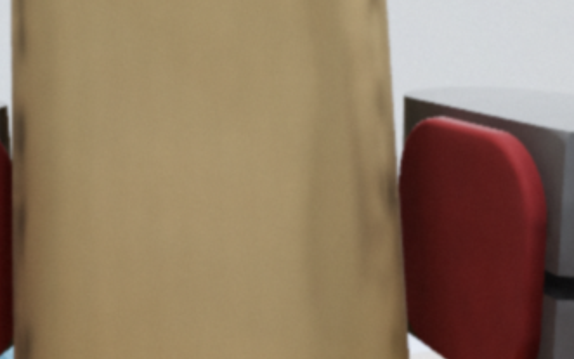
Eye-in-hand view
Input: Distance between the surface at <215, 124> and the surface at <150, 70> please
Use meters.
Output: about 0.011 metres
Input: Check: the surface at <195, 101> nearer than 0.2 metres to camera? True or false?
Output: true
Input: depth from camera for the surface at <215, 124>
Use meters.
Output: about 0.120 metres
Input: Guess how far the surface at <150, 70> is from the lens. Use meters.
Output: about 0.120 metres
